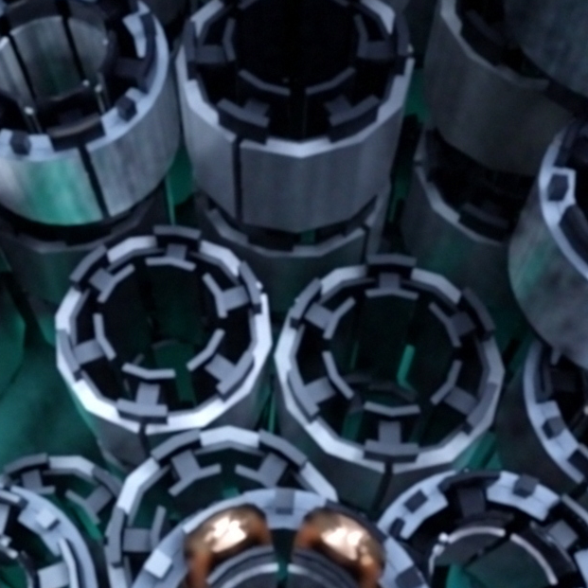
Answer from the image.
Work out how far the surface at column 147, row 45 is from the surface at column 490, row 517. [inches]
3.4 inches
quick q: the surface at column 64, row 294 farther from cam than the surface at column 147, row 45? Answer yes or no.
Yes
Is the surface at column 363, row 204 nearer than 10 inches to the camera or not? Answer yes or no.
Yes
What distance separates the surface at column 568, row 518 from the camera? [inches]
6.2 inches
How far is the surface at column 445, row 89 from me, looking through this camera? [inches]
6.7 inches
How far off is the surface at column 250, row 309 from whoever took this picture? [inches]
6.9 inches
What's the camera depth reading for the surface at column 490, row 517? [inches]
6.1 inches
